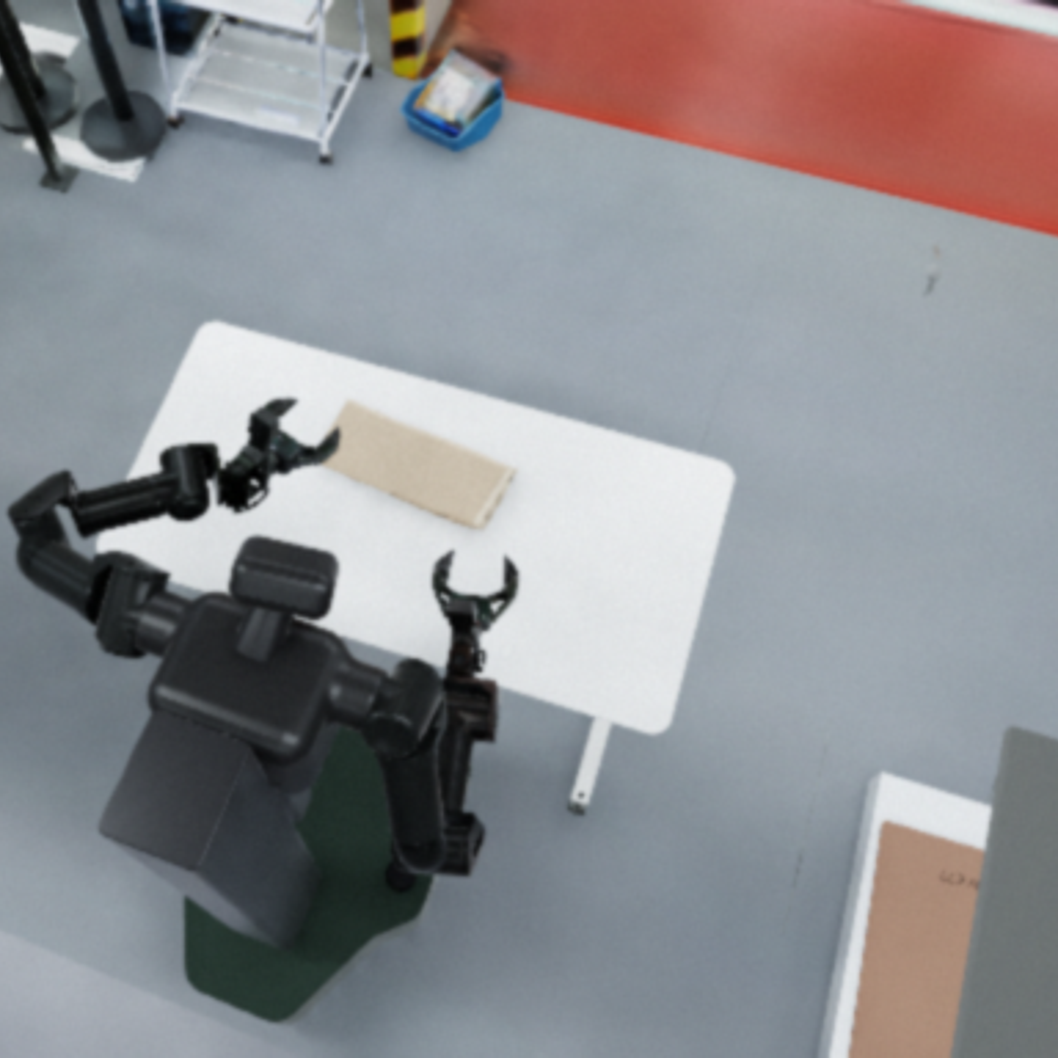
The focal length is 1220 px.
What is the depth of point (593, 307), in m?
3.609
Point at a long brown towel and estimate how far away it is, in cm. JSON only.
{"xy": [433, 483], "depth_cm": 246.8}
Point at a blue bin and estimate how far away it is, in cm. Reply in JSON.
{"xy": [483, 128], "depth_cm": 386.6}
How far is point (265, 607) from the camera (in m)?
1.735
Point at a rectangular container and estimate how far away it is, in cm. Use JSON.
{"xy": [480, 95], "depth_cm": 384.6}
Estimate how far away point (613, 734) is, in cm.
307.2
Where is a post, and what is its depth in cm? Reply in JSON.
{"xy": [100, 48], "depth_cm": 367.9}
